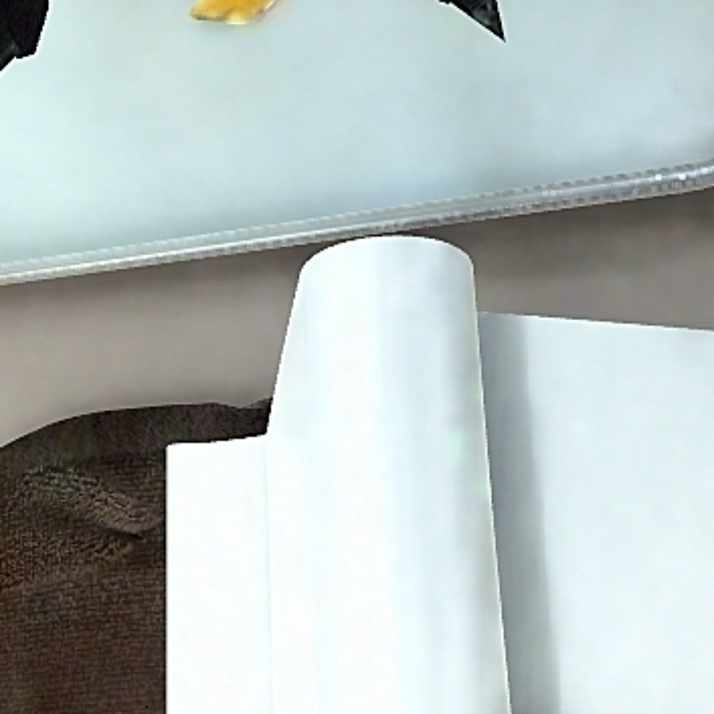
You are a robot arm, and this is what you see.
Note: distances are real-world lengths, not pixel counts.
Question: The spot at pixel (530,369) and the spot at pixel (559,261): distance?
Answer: about 139 mm

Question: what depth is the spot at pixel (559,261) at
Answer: about 323 mm

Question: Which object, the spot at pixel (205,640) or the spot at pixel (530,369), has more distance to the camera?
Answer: the spot at pixel (205,640)

